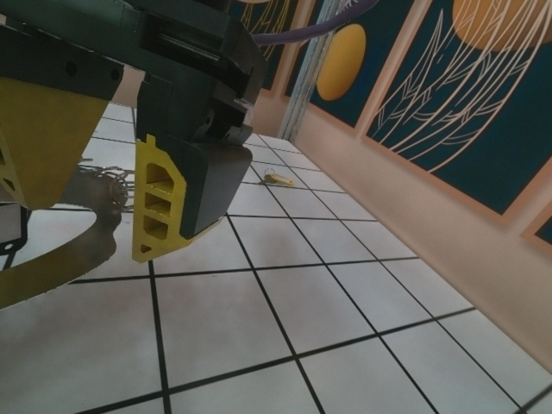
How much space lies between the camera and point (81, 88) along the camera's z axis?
13.0 centimetres

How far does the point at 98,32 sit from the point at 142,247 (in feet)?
0.253

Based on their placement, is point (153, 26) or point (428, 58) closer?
point (153, 26)

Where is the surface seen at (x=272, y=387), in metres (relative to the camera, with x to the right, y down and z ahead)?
(-0.002, 0.130, 0.203)

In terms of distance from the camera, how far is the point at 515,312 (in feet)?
1.259

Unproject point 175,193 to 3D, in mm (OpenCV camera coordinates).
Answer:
(-35, -5, 97)

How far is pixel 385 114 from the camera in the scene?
0.585m

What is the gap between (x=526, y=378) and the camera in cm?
29.9

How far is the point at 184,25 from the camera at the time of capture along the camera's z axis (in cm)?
8.0

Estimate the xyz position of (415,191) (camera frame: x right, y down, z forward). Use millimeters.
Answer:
(256, -29, 518)

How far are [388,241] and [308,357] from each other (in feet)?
0.956

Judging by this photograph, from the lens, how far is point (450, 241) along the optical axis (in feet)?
1.510

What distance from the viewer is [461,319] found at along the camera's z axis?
0.350m

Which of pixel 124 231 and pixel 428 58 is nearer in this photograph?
pixel 124 231

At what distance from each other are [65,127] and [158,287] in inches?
6.09

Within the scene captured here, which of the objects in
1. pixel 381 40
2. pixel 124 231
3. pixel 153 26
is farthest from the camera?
pixel 381 40

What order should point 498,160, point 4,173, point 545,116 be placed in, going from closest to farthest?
point 4,173
point 545,116
point 498,160

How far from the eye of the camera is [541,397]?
28.3 centimetres

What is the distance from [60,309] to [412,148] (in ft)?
1.814

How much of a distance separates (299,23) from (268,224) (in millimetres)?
599

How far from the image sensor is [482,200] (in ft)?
1.391

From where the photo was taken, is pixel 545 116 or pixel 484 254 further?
pixel 484 254

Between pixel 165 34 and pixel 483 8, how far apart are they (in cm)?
56.0
